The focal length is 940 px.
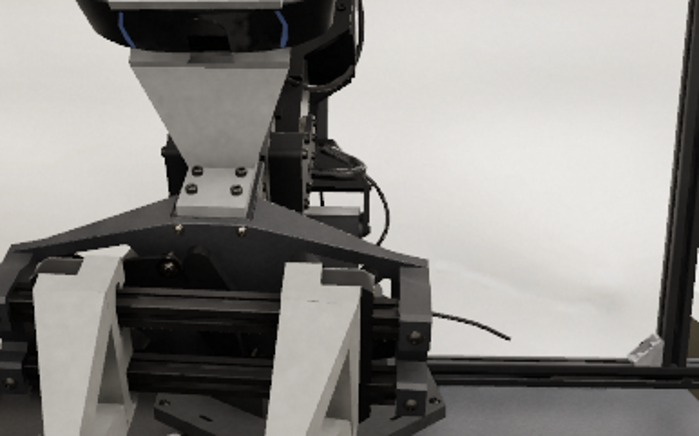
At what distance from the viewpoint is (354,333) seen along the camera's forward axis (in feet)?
0.97

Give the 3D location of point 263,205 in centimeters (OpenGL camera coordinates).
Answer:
(-3.1, 0.5, -33.0)

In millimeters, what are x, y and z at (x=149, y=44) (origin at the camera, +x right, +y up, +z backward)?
(-68, 59, -314)

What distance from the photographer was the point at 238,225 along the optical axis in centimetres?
31.9

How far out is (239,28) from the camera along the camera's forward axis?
0.30m

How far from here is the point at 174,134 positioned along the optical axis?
0.33 metres

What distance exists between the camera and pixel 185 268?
324 mm

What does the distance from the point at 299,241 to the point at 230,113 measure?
2.04 inches

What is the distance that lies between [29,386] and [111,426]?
0.05 m

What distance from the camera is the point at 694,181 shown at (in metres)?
0.77

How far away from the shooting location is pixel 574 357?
0.82m

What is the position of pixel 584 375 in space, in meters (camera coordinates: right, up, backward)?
(0.193, -0.131, -0.808)

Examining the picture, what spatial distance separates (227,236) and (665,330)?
1.857ft

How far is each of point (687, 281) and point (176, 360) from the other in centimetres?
56.4

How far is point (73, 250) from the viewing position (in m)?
0.33

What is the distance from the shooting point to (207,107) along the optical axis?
1.076ft
